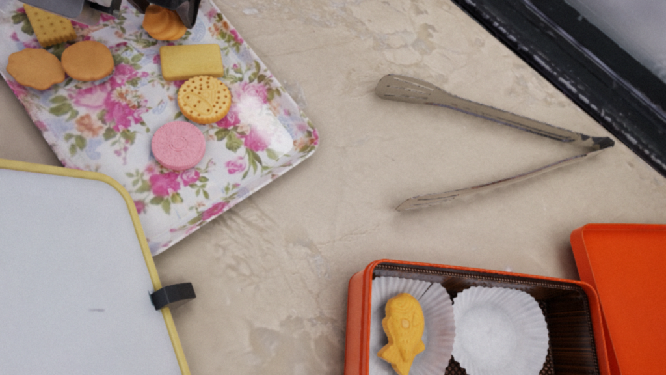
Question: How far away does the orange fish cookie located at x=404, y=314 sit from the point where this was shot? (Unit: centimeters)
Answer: 36.1

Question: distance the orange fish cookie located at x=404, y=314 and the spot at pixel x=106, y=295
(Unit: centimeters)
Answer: 22.1

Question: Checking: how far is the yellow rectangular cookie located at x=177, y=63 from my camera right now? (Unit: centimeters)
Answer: 42.2

